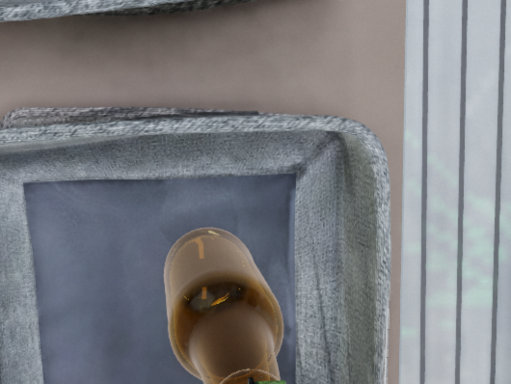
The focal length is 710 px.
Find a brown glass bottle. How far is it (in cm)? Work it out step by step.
Position in the image: (235, 304)
Edge pixels: (181, 364), (280, 309)
Apparent size = sqrt((280 - 181)**2 + (364 - 309)**2) = 113 px
Real size ~ 5.1 cm
Depth = focal length * real size / apparent size = 710 * 5.1 / 113 = 32.0 cm
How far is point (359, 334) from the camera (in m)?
0.392
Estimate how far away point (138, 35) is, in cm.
40.9
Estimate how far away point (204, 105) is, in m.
0.417
